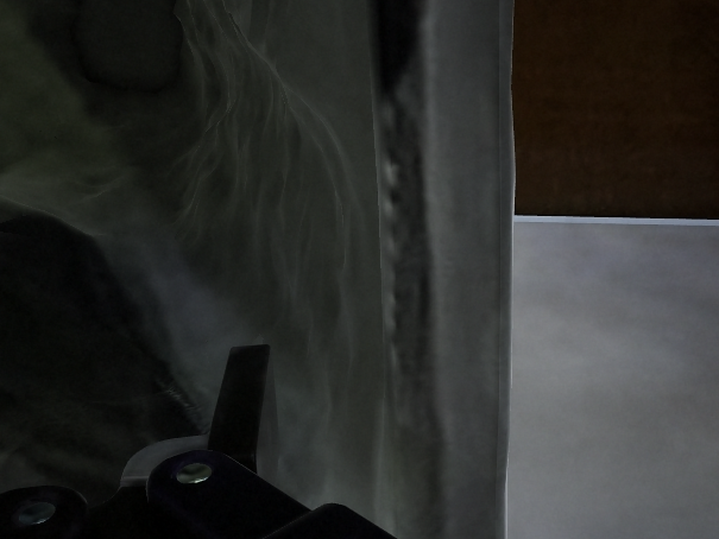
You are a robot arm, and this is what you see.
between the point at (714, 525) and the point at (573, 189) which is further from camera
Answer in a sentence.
The point at (573, 189) is further away.

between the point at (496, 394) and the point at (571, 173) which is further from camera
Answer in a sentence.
The point at (571, 173) is further away.

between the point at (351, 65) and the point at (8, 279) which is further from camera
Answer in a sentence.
The point at (8, 279) is further away.

